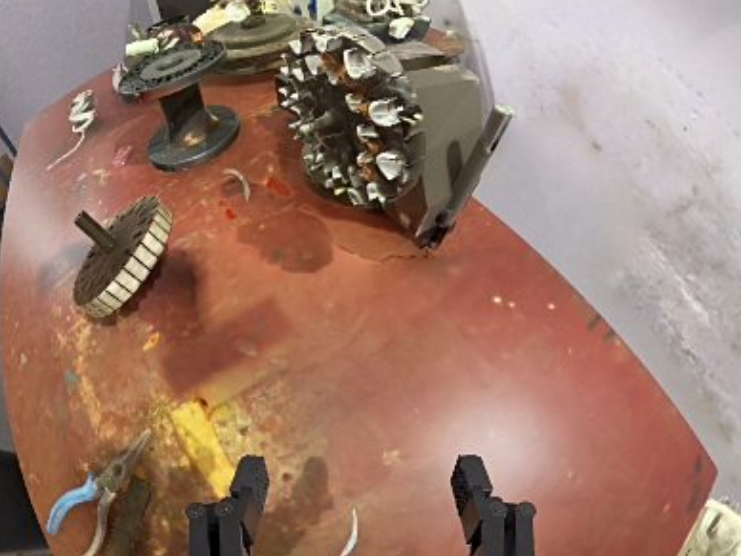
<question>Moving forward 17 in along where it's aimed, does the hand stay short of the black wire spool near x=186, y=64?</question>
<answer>No</answer>
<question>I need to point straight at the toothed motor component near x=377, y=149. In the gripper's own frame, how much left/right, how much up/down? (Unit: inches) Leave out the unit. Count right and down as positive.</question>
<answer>0.4, -4.4</answer>
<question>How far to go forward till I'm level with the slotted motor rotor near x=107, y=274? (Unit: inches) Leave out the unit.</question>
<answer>5.5</answer>
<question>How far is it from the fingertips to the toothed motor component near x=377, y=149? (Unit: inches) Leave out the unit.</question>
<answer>6.1</answer>
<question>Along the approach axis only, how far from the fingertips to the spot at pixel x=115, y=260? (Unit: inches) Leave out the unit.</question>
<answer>5.9</answer>
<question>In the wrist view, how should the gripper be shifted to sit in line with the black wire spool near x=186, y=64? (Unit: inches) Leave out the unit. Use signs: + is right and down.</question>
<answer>-7.6, -9.3</answer>
